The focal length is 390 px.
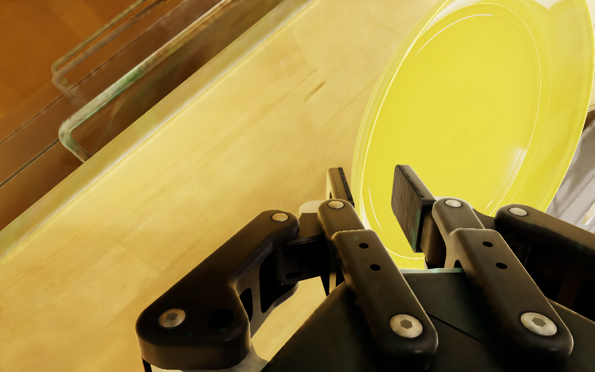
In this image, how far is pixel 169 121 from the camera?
5.44 inches

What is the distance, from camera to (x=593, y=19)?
0.839 feet

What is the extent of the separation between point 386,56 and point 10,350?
18.8cm

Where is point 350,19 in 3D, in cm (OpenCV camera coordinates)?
(2.2, -6.9, 16.0)

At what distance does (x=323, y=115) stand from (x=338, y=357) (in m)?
0.116

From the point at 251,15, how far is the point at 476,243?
0.284 meters

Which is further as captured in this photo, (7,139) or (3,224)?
(7,139)

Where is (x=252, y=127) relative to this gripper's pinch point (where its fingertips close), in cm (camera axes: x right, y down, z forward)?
(-4.9, -2.3, -1.7)

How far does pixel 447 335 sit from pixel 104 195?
0.115 meters

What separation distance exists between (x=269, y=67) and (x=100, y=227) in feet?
0.281

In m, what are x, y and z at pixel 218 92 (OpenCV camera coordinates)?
(-0.029, -0.035, 0.142)

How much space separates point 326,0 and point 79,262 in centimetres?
13.5

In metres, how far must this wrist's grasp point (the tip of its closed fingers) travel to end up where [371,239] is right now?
0.075

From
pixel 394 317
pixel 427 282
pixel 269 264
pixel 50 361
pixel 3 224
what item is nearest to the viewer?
pixel 394 317

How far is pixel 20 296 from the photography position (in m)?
0.131

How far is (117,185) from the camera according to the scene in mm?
135

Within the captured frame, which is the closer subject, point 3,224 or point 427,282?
point 427,282

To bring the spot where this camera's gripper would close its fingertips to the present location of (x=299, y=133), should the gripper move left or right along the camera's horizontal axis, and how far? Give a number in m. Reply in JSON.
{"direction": "left", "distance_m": 0.030}

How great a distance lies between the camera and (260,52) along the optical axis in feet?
0.476

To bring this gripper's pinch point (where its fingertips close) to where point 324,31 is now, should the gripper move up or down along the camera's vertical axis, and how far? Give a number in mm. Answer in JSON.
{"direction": "up", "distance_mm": 62}

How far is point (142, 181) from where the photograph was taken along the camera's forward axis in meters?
0.139

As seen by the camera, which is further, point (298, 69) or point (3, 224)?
point (3, 224)

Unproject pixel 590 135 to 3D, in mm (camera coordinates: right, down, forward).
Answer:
(216, -37, 285)

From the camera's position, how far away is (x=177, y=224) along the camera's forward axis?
15.2cm

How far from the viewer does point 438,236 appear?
126 millimetres

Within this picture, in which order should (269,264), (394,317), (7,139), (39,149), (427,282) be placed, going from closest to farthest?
(394,317) → (427,282) → (269,264) → (39,149) → (7,139)

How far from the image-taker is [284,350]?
0.077 m
